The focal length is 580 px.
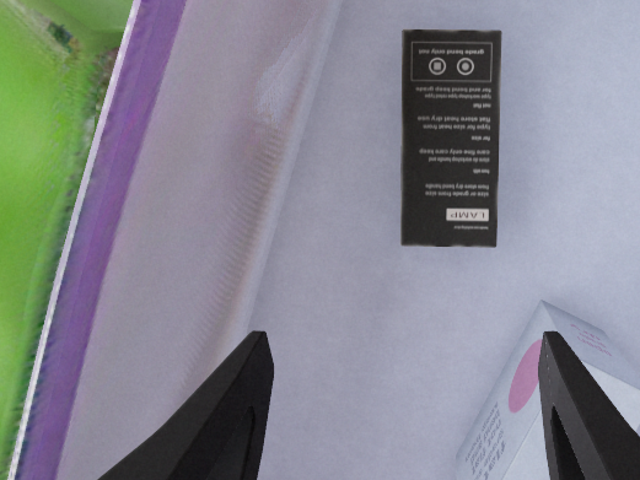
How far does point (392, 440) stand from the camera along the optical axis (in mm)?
282

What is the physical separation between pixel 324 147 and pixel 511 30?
0.097 metres

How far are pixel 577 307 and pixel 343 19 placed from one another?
16.6cm

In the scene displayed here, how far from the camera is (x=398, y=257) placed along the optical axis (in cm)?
26.3

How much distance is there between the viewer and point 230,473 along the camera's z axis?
12.4cm

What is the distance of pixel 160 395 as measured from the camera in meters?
0.204

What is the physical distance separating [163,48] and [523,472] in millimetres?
180

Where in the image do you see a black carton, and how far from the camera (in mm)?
[450,125], 210 mm

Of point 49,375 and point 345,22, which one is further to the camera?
point 345,22

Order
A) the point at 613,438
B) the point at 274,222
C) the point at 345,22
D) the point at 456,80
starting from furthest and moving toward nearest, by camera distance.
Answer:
the point at 274,222, the point at 345,22, the point at 456,80, the point at 613,438

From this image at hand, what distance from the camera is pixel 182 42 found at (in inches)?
5.25

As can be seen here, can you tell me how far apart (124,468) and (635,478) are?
0.243ft

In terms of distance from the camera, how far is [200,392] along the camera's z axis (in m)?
0.113

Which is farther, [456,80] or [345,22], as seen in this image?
[345,22]

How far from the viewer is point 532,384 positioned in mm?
219

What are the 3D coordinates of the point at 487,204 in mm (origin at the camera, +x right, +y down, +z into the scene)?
(64, -14, 213)

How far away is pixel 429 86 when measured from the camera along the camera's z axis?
8.21 inches

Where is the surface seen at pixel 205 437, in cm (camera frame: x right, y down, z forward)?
(-1.7, 3.1, 10.5)
